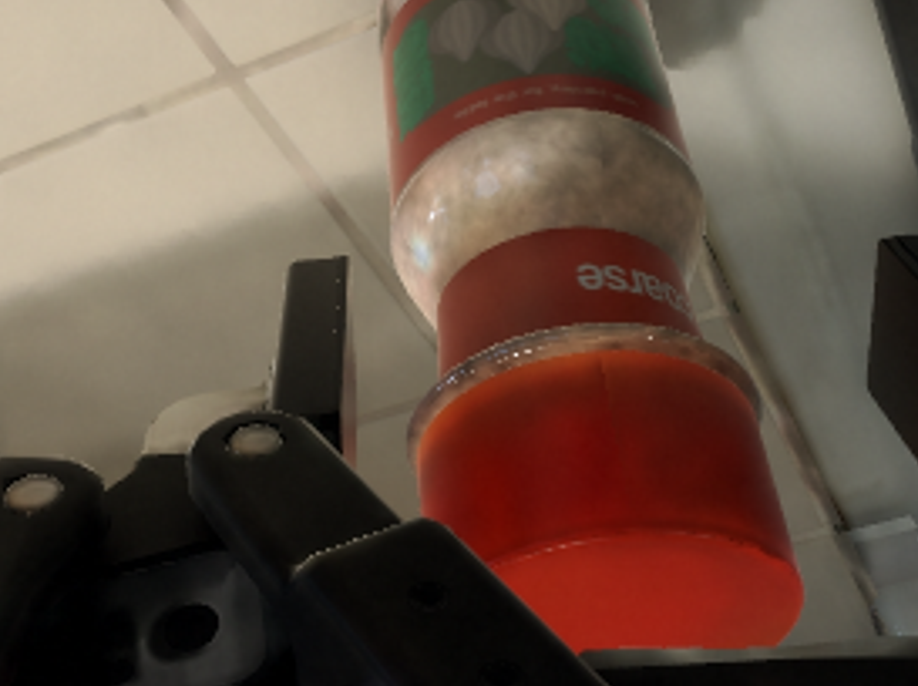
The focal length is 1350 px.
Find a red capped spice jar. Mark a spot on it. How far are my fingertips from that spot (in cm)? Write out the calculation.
Where the fingertips would meet: pixel (602, 295), depth ≈ 16.9 cm
Red capped spice jar: pixel (519, 250), depth ≈ 17.3 cm
Forward = object depth - fingertip depth = 17.3 - 16.9 = 0.4 cm
Right of the fingertips ≈ -1.0 cm
Down from the fingertips ≈ -0.5 cm
Straight-line distance = √(forward² + right² + down²) = √(0.4² + (-1.0)² + (-0.5)²) = 1.2 cm
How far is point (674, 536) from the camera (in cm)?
13.9
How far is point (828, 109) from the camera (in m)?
0.27
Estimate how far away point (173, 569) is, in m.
0.11
